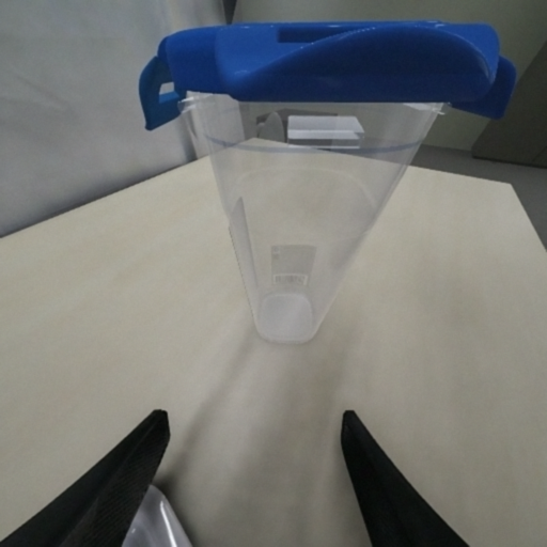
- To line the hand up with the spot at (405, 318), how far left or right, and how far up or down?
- Right: 14.5 centimetres; up: 2.1 centimetres
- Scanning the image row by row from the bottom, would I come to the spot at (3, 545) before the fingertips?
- Yes
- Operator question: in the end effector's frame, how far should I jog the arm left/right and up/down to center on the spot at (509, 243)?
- Right: 35.0 centimetres; up: 9.3 centimetres
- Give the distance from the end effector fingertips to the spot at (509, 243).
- 40.5 centimetres
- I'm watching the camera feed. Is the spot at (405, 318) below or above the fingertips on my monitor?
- Above
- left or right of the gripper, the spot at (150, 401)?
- Left
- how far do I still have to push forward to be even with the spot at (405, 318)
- 8.8 centimetres
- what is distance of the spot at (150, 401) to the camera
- 14.0 centimetres
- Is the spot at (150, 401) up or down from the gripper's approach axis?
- Down
